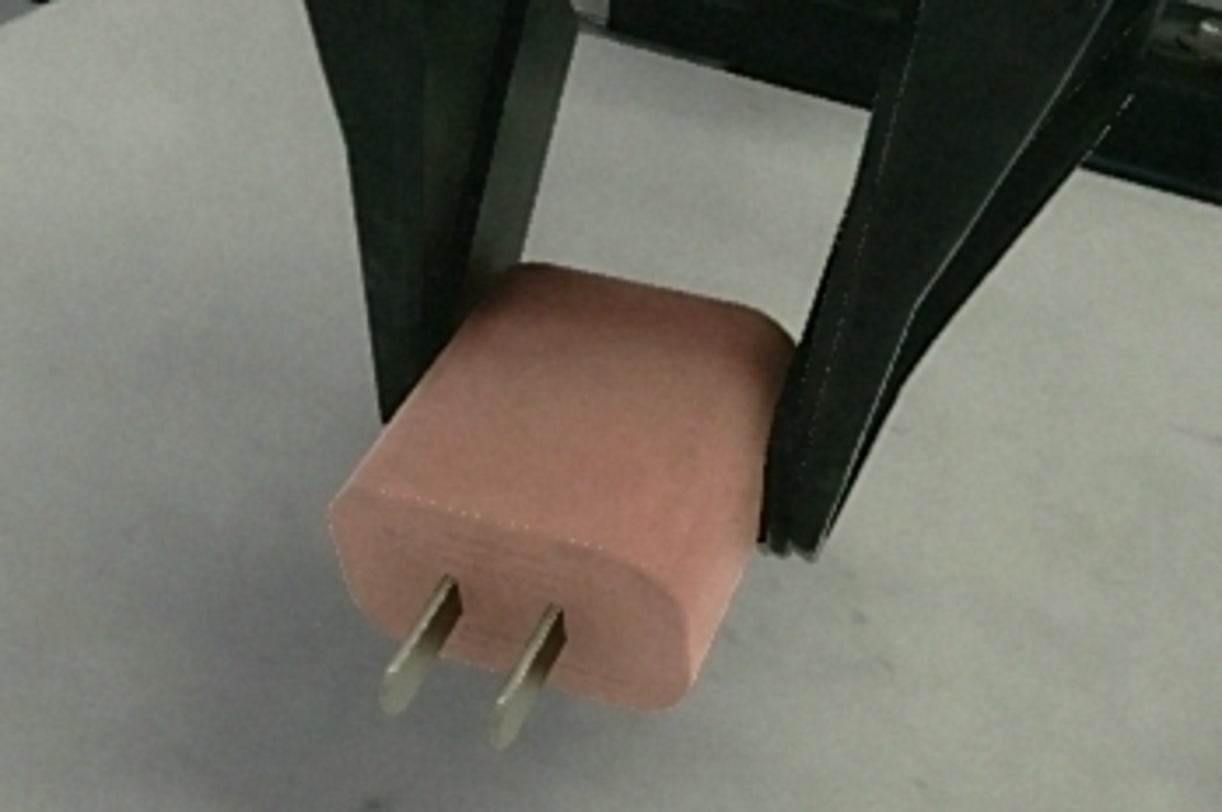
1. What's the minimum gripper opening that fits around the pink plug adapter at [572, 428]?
approximately 4.5 cm
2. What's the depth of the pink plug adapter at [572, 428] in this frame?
approximately 16.2 cm
